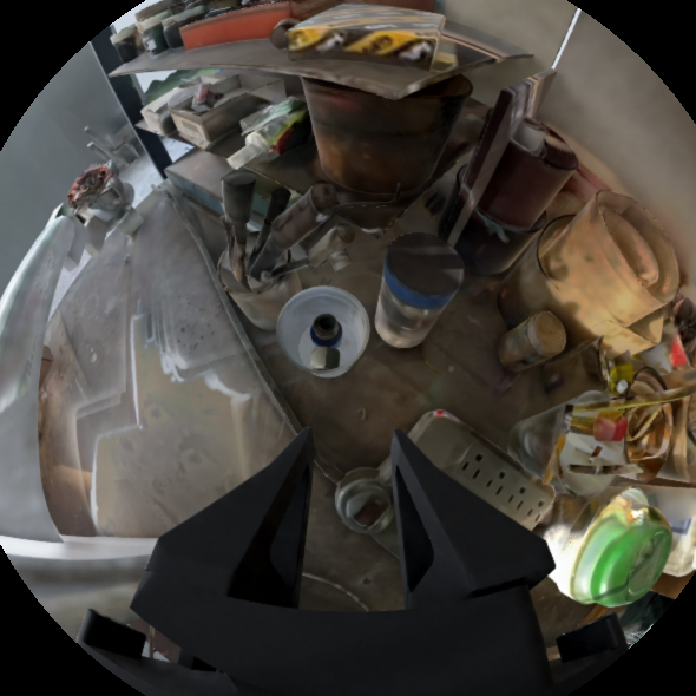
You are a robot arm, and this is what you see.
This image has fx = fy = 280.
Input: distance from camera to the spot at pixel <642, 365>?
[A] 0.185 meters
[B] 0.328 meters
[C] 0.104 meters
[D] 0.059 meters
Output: A
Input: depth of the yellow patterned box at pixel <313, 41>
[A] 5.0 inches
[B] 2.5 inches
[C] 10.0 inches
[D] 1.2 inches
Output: B
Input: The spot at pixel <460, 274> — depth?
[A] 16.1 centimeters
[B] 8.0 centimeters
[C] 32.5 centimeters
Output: A
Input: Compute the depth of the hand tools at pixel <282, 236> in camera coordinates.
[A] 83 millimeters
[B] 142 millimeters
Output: B
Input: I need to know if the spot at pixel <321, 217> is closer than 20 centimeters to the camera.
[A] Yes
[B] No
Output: A
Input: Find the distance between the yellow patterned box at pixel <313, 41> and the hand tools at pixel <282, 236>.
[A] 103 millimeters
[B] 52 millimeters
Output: A
